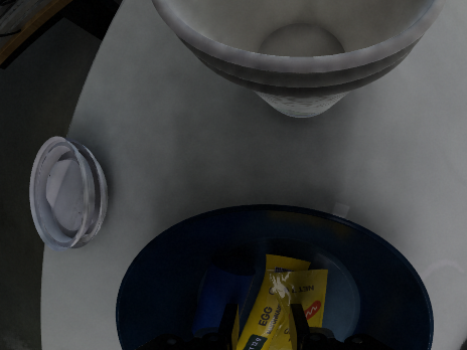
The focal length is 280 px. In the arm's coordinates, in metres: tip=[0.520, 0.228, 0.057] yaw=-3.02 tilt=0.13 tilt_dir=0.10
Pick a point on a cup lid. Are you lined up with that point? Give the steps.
Cup lid: pixel (63, 210)
Going straight down, the gripper lands at: (267, 302)
Gap right in the picture ≈ -0.172 m
Gap up in the picture ≈ 0.052 m
Picture right, in the arm's axes = (cos(yaw), sin(yaw)) = (cos(-3.02), sin(-3.02)) = (-0.993, -0.121)
Picture up, in the arm's axes = (-sin(yaw), cos(yaw)) = (0.121, -0.993)
Move = gap right × picture right + gap up × picture up = -0.172 × (-0.993, -0.121) + 0.052 × (0.121, -0.993) = (0.177, -0.031) m
Goal = tip + move = (0.520, 0.228) + (0.177, -0.031) = (0.697, 0.197) m
Distance to move = √(0.177² + (-0.031)²) = 0.180 m
Lined up (within 0.02 m)? 0.180 ≥ 0.02, so no
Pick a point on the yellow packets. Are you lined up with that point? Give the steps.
Yellow packets: pixel (265, 324)
Going straight down, the gripper lands at: (267, 302)
Gap right in the picture ≈ -0.001 m
Gap up in the picture ≈ -0.018 m
Picture right, in the arm's axes = (cos(yaw), sin(yaw)) = (cos(-3.02), sin(-3.02)) = (-0.993, -0.121)
Picture up, in the arm's axes = (-sin(yaw), cos(yaw)) = (0.121, -0.993)
Move = gap right × picture right + gap up × picture up = -0.001 × (-0.993, -0.121) + (-0.018) × (0.121, -0.993) = (-0.001, 0.018) m
Goal = tip + move = (0.520, 0.228) + (-0.001, 0.018) = (0.519, 0.246) m
Distance to move = √((-0.001)² + 0.018²) = 0.018 m
Lined up (within 0.02 m)? 0.018 < 0.02, so yes
